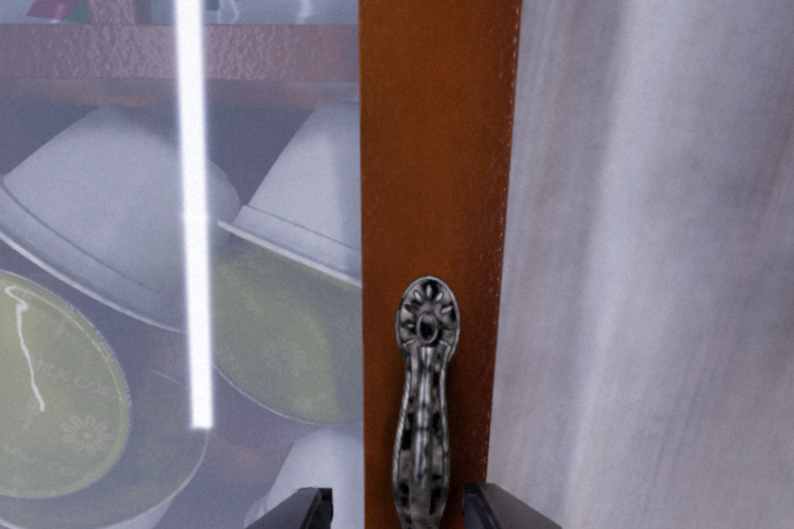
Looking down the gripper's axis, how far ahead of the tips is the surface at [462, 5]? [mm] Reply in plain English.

The forward offset of the surface at [462, 5] from the gripper's fingertips along the gripper's pointing direction is 15mm.

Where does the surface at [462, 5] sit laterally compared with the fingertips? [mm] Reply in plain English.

To be in line with the surface at [462, 5], the fingertips should slide 8mm to the right.

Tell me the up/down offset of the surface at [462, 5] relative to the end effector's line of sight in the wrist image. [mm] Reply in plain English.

Looking through the wrist camera, the vertical separation between the gripper's forward line and the surface at [462, 5] is 68mm up.

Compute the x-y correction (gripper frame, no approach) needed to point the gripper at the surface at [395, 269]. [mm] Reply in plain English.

Aligning the claw with the surface at [395, 269] in the gripper's frame takes 2mm to the left and 32mm up.

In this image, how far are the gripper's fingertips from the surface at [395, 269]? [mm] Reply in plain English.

The surface at [395, 269] is located 35mm from the end effector's fingertips.

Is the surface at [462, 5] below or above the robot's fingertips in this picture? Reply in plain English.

In the picture, the surface at [462, 5] is above the robot's fingertips.

